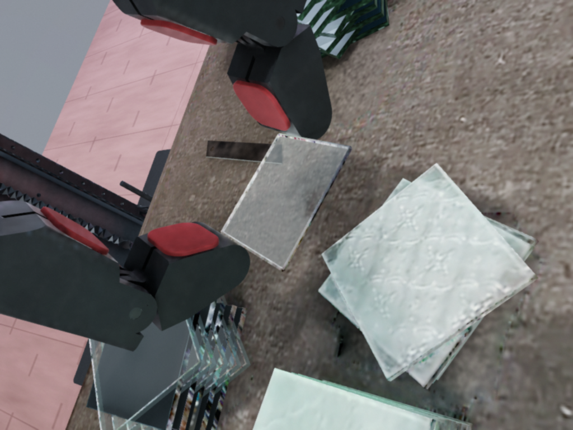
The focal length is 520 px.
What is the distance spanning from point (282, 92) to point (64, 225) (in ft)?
0.385

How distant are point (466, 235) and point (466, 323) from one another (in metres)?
0.047

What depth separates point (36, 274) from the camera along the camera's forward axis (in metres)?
0.203

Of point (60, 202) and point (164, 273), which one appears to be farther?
point (60, 202)

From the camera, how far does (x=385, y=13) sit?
0.407 m

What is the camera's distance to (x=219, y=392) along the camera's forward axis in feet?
1.159

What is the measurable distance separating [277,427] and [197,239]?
0.334 ft

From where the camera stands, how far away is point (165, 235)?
26.4 cm

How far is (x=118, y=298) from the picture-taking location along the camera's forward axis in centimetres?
22.9

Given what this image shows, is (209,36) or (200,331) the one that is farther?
(200,331)

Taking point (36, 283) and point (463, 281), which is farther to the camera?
point (463, 281)

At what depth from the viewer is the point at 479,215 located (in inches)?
10.95

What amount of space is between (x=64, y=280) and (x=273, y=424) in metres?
0.125

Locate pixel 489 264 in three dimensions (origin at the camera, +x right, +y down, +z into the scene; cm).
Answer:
(10.3, 2.5, 26.3)

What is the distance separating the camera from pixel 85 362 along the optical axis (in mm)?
1008

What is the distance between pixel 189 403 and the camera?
32.9 centimetres

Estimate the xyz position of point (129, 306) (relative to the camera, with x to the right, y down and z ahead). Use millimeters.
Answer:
(-71, 41, 234)
